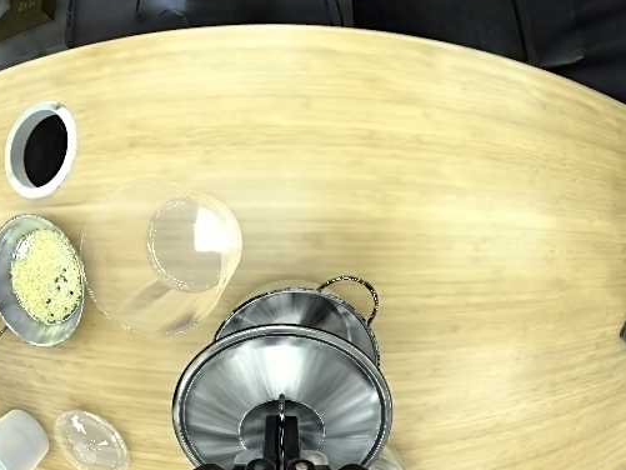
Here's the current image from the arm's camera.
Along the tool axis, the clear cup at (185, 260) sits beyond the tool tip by 11.2 centimeters.
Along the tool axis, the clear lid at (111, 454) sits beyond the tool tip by 11.1 centimeters.
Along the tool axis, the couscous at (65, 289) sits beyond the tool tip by 11.2 centimeters.
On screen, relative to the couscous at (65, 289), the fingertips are lower.
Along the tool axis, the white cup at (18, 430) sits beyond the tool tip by 8.1 centimeters.
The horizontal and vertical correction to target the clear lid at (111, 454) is 18.1 centimeters left and 13.2 centimeters down.
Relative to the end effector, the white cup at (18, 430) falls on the left.
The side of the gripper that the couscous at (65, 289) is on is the left.
